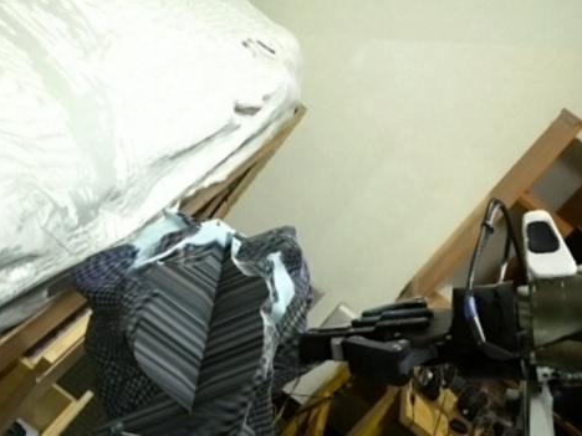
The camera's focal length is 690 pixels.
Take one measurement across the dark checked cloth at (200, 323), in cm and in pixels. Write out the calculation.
True size ~ 18.9 cm
Opposite edges: (84, 341), (309, 308)
Size in pixels = sqrt((309 - 84)**2 + (341 - 308)**2) = 227 px
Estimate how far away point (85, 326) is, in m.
1.153
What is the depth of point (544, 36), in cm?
220.7
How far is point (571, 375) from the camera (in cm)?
48.7
